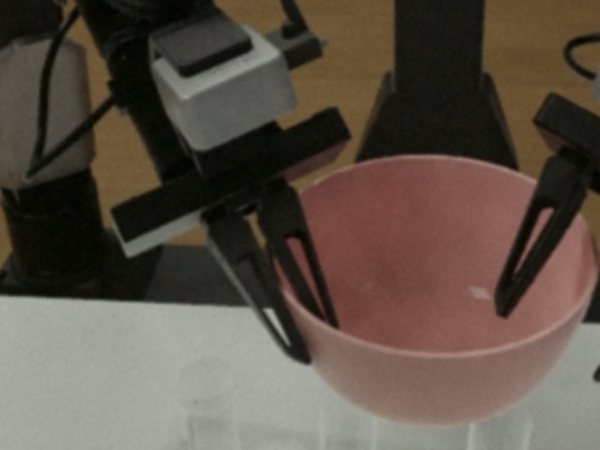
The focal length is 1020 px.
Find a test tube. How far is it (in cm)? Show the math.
Pixel: (211, 435)
Edges: (181, 415), (236, 413)
Size in pixels = √((236 - 181)² + (415 - 413)²) = 55 px
Real size ≈ 2.8 cm
Depth = focal length × real size / size in pixels = 1020 × 2.8 / 55 = 51.9 cm
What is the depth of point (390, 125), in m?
0.851
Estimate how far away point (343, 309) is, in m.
0.513
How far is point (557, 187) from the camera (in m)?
0.432
